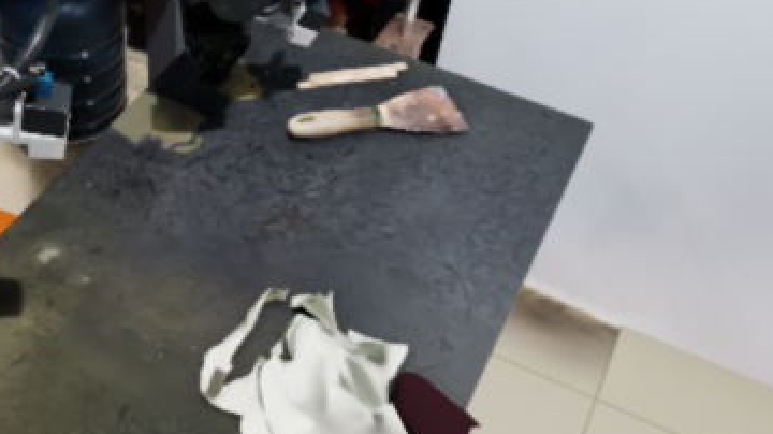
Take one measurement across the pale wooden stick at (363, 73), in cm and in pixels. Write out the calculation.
Actual size ≈ 13.0 cm
Endpoints: (298, 82), (407, 68)
Size in the image = √((407 - 298)² + (82 - 68)²) = 110 px
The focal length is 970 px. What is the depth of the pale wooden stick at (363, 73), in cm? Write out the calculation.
Depth = focal length · actual size / size in the image = 970 · 13.0 / 110 = 114.6 cm
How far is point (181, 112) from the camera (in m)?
1.042
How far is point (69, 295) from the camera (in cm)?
86.4
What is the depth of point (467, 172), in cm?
100.6
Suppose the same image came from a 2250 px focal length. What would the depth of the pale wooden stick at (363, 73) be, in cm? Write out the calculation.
Depth = focal length · actual size / size in the image = 2250 · 13.0 / 110 = 265.9 cm
